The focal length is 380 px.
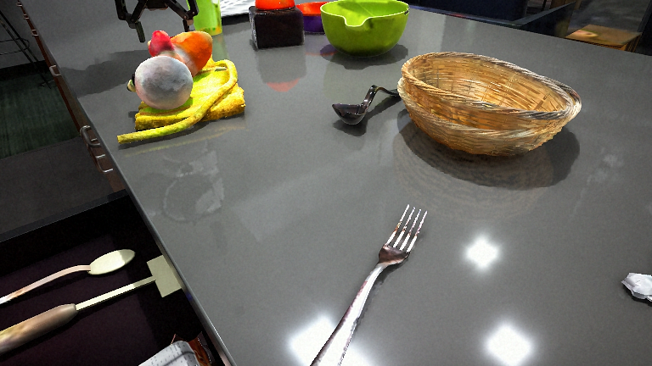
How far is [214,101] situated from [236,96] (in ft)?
0.120

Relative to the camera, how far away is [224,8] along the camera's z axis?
44.81 inches

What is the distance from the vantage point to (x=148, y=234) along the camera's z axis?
557mm

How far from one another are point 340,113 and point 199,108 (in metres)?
0.220

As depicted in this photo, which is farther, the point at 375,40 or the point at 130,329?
the point at 375,40

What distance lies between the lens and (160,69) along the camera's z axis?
54.6 cm

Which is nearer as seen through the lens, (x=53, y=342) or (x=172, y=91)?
(x=53, y=342)

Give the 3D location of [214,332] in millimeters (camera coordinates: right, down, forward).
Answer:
(-86, 115, 291)

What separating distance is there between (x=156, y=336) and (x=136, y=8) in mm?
622

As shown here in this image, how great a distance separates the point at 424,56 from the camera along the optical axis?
22.79 inches

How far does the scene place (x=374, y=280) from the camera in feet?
1.024

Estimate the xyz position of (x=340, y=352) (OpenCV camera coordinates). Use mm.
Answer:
(11, 121, 272)

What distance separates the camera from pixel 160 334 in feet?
1.390

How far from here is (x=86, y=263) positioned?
1.681 ft

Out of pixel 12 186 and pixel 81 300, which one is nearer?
pixel 81 300

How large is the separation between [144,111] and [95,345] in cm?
33.2

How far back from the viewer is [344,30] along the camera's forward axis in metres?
0.748
